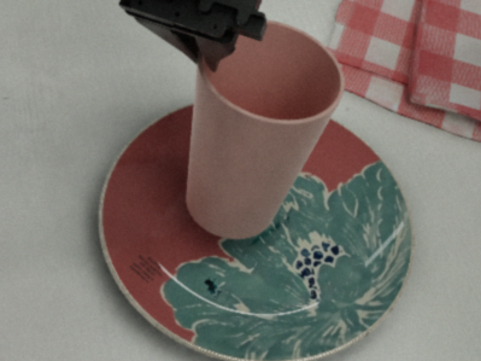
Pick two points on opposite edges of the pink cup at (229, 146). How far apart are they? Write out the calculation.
Actual size: about 13.9 cm
Opposite edges: (191, 214), (296, 28)
Apparent size = sqrt((296 - 191)^2 + (214 - 28)^2) = 214 px
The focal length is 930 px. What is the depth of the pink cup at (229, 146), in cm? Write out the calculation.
Depth = focal length * actual size / apparent size = 930 * 13.9 / 214 = 60.4 cm
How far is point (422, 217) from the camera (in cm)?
69.9
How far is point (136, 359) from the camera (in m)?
0.579
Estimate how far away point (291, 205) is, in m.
0.669
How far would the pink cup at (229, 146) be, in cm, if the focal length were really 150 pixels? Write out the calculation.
Depth = focal length * actual size / apparent size = 150 * 13.9 / 214 = 9.7 cm
